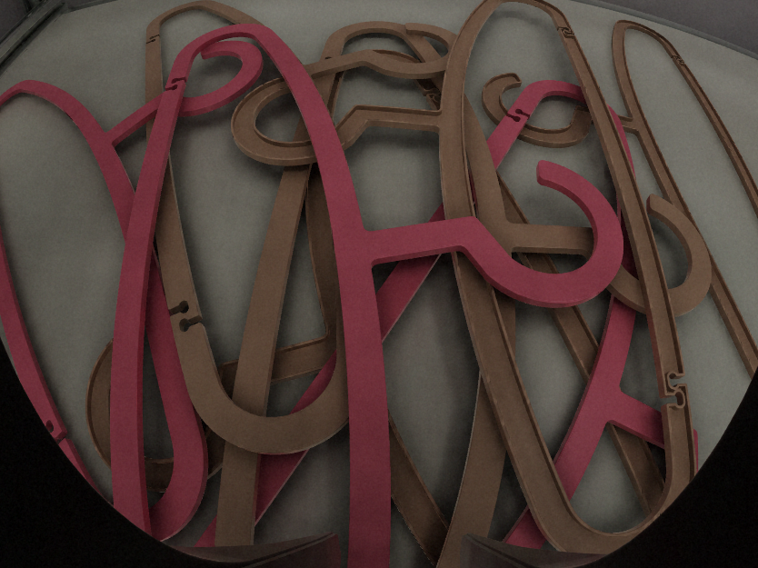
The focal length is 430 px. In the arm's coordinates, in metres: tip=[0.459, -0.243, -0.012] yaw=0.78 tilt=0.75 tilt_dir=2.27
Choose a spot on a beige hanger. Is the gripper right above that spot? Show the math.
Beige hanger: at (479, 316)
Going straight down, the gripper lands at: (393, 533)
Offset right in the image: about 0.032 m
Offset up in the image: about 0.084 m
Image right, in the arm's axes = (cos(yaw), sin(yaw)) = (cos(0.78), sin(0.78)) = (0.711, 0.703)
Image up, in the arm's axes = (-sin(yaw), cos(yaw)) = (-0.703, 0.711)
Move = offset right * image right + offset up * image up = 0.032 * (0.711, 0.703) + 0.084 * (-0.703, 0.711) = (-0.036, 0.082) m
Target = tip + move = (0.459, -0.243) + (-0.036, 0.082) = (0.423, -0.161) m
Distance to move = sqrt((-0.036)^2 + 0.082^2) = 0.090 m
Lined up (within 0.02 m)? 0.090 >= 0.02, so no
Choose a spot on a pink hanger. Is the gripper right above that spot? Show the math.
Pink hanger: at (127, 401)
Going straight down, the gripper lands at: (393, 533)
Offset right in the image: about -0.103 m
Offset up in the image: about 0.038 m
Image right, in the arm's axes = (cos(yaw), sin(yaw)) = (cos(0.78), sin(0.78)) = (0.711, 0.703)
Image up, in the arm's axes = (-sin(yaw), cos(yaw)) = (-0.703, 0.711)
Move = offset right * image right + offset up * image up = -0.103 * (0.711, 0.703) + 0.038 * (-0.703, 0.711) = (-0.100, -0.045) m
Target = tip + move = (0.459, -0.243) + (-0.100, -0.045) = (0.359, -0.288) m
Distance to move = sqrt((-0.100)^2 + (-0.045)^2) = 0.110 m
Lined up (within 0.02 m)? 0.110 >= 0.02, so no
